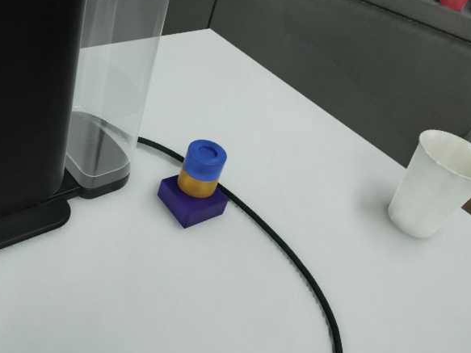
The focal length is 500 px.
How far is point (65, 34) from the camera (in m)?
0.362
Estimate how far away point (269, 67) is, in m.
1.464
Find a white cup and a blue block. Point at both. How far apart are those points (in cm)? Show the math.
White cup: pixel (437, 163), depth ≈ 53.0 cm
Blue block: pixel (208, 153), depth ≈ 50.1 cm
Offset across the image ≈ 24.5 cm
Depth offset = 53.0 - 50.1 = 2.9 cm
Straight-line distance = √(offset across the image² + depth offset²) = √(24.5² + 2.9²) = 24.7 cm
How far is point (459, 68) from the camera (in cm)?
130.1
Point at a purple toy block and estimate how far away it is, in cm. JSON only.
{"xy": [178, 203], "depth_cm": 50.1}
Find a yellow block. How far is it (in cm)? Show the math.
Location: (201, 187)
Edge pixels: (178, 175), (214, 190)
Apparent span = √((214 - 178)² + (190 - 175)²) = 39 px
True span ≈ 4.0 cm
Distance = focal length · true span / apparent span = 500 · 4.0 / 39 = 51.3 cm
